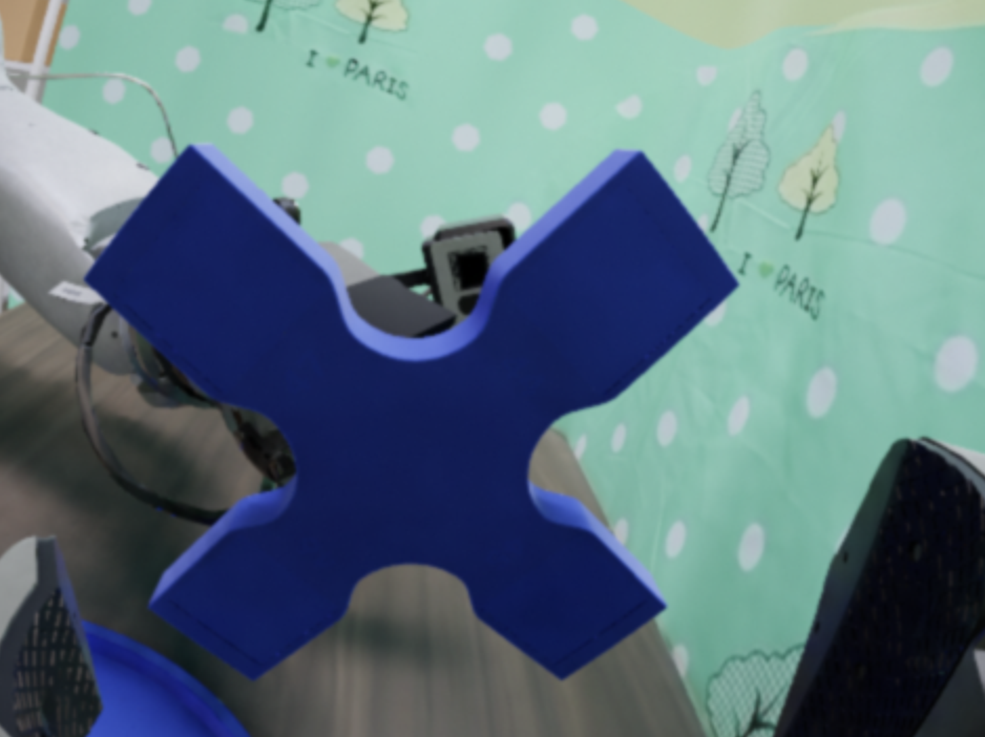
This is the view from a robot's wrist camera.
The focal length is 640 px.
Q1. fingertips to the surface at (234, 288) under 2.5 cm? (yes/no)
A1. no

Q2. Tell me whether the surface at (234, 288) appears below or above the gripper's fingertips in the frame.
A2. above

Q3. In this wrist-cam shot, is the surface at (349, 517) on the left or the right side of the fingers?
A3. left

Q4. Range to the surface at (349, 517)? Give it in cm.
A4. roughly 11.4 cm

